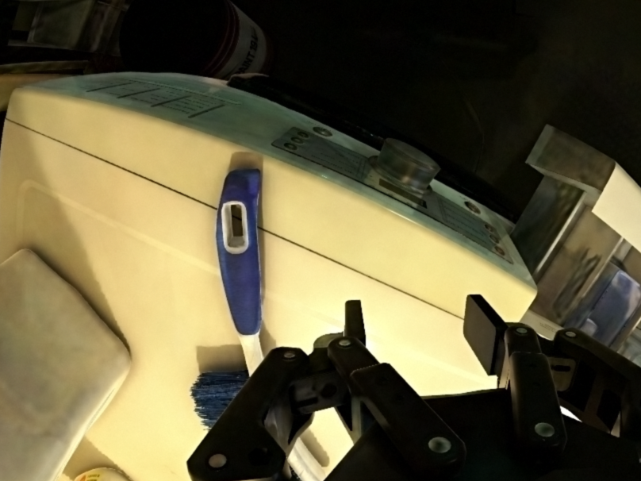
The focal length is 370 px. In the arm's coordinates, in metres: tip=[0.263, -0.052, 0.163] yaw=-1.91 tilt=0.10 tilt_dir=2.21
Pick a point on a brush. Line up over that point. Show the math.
Brush: at (243, 185)
Spot straight below the gripper: (397, 252)
Offset right in the image ≈ -0.094 m
Offset up in the image ≈ 0.051 m
Image right, in the arm's axes = (cos(yaw), sin(yaw)) = (cos(-1.91), sin(-1.91)) = (-0.333, -0.943)
Image up, in the arm's axes = (-sin(yaw), cos(yaw)) = (0.943, -0.333)
Move = offset right × image right + offset up × image up = -0.094 × (-0.333, -0.943) + 0.051 × (0.943, -0.333) = (0.079, 0.072) m
Target = tip + move = (0.263, -0.052) + (0.079, 0.072) = (0.342, 0.020) m
Distance to move = √(0.079² + 0.072²) = 0.107 m
Lined up to begin with (within 0.02 m)? 0.107 ≥ 0.02, so no
